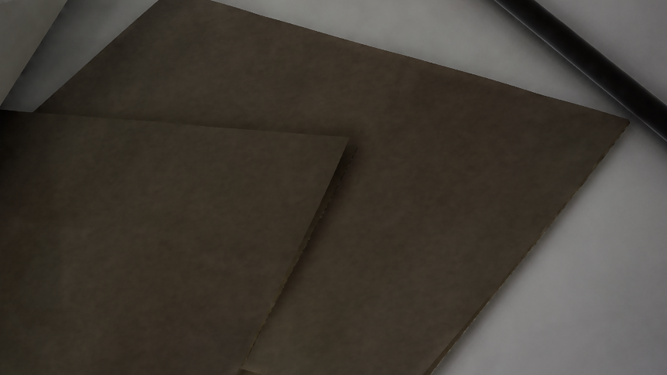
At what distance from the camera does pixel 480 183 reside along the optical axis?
0.461m

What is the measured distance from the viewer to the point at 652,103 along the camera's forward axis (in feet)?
1.498

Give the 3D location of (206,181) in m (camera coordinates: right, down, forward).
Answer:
(-0.033, -0.002, 0.485)

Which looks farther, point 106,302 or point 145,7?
point 145,7

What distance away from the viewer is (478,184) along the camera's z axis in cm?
46.1

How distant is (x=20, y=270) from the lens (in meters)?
0.483

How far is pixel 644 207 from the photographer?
443mm

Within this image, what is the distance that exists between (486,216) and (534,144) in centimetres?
2.6

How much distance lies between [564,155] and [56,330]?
5.32 inches

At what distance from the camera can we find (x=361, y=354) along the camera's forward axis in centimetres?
42.9

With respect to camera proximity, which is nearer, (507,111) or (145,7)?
(507,111)

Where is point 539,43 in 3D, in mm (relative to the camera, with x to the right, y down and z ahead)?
(56, -39, 497)

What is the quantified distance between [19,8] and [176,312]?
0.113m

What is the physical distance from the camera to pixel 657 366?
16.06 inches

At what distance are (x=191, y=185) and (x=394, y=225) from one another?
6.0 cm

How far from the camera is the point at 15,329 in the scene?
46.8 centimetres

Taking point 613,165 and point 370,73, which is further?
point 370,73
